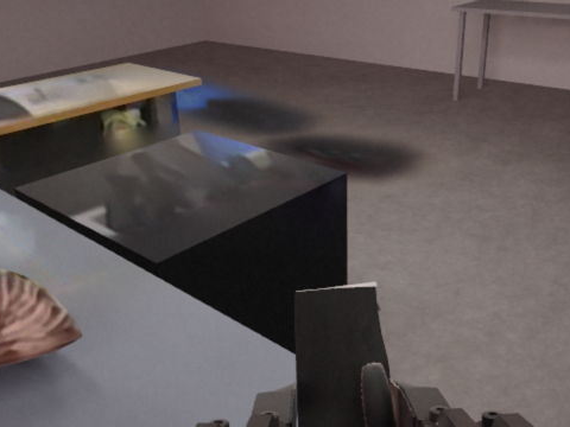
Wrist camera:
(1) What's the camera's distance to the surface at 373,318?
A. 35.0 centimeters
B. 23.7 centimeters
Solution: B.
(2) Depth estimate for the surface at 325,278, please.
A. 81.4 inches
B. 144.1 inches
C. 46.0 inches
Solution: A.
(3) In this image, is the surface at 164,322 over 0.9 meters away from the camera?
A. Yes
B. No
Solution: A.
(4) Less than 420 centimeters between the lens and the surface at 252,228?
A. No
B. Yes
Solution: B.
